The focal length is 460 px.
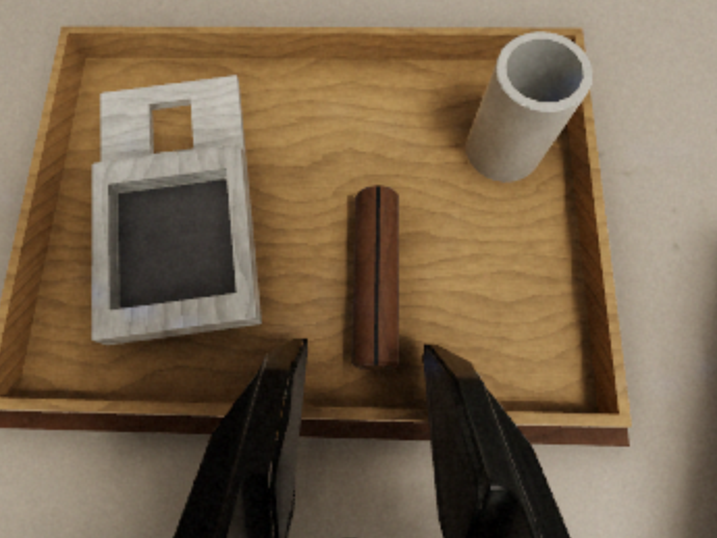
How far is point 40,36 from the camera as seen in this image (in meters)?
0.177

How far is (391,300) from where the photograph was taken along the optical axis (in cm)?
12.6

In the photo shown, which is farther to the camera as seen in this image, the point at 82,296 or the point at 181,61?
the point at 181,61

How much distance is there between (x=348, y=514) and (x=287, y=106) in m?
0.129

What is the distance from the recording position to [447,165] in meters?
0.154

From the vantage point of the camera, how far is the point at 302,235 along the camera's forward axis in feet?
0.475

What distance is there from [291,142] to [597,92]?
0.350ft

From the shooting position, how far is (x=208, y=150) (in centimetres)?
14.6

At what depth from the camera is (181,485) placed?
0.407ft

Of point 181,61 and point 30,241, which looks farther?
point 181,61

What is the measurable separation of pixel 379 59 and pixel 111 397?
139 mm

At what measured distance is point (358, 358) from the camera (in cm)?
12.1

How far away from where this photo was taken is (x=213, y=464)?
7.7cm

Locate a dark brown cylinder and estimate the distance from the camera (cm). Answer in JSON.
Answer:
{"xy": [368, 258], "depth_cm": 12.9}

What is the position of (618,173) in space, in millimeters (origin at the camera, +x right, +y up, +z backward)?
(85, 30, -159)

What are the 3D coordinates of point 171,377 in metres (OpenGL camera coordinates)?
(-0.054, -0.032, -0.130)

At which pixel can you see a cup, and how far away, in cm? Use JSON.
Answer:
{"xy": [524, 119], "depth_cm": 12.4}

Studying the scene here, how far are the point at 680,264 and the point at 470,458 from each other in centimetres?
11.3
